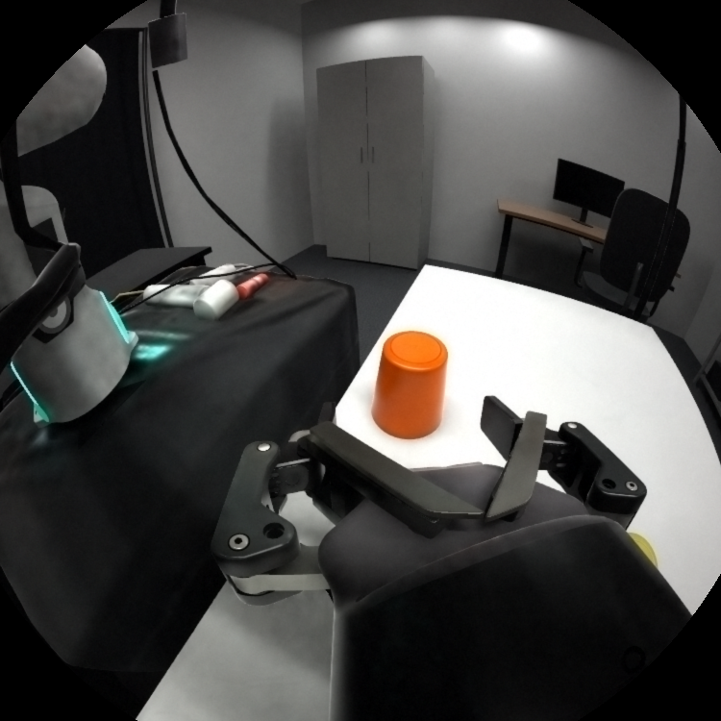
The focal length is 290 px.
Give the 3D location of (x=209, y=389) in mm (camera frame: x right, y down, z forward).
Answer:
(-151, 29, 261)

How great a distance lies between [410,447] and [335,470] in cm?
19.0

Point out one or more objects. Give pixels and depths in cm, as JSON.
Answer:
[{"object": "white cylinder", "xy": [213, 310], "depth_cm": 33.9}, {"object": "orange cup", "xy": [422, 388], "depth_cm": 23.7}]

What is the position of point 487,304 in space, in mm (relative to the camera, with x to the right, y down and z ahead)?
(231, -102, 483)

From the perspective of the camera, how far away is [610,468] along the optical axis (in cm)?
7.3

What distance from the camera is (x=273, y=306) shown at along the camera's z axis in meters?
0.371

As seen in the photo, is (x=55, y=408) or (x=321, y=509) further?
(x=55, y=408)

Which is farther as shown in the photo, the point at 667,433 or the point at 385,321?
the point at 385,321

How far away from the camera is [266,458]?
0.318 ft

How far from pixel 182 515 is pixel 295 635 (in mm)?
129

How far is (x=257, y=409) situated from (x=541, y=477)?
0.286 meters

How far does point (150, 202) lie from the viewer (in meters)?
1.209

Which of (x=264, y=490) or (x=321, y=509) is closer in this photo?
(x=264, y=490)

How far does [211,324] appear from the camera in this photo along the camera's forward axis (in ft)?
1.133

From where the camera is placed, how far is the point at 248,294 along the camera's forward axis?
0.387 m

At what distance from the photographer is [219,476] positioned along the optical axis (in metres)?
0.222

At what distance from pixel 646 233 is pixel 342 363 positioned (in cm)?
158.3

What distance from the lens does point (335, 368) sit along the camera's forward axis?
1.418 ft
